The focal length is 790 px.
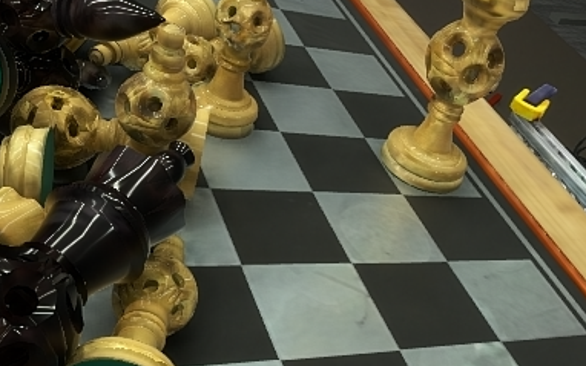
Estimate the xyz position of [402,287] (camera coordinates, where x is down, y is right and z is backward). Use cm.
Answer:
(3.5, 3.7, -26.2)

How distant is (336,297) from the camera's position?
248 mm

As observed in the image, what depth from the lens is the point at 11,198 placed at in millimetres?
204

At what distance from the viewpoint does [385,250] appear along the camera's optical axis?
0.907ft

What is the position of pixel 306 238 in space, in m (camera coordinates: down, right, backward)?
(0.019, 0.005, -0.269)

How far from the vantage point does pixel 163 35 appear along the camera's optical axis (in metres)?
0.21

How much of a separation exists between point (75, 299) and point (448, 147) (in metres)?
0.18

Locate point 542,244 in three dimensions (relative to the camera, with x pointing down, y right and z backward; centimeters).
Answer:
(2.5, 10.1, -31.0)

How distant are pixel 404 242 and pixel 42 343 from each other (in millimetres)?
153

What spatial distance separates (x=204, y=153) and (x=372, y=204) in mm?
65

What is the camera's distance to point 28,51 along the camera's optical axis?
0.835ft

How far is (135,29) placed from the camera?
244 mm

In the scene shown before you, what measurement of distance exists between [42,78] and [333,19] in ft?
0.69

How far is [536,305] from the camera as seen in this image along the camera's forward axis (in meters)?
0.27

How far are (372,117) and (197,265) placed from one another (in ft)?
0.47

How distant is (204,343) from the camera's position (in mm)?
217

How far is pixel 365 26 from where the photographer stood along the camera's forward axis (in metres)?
0.44

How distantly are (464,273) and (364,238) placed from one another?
0.04m
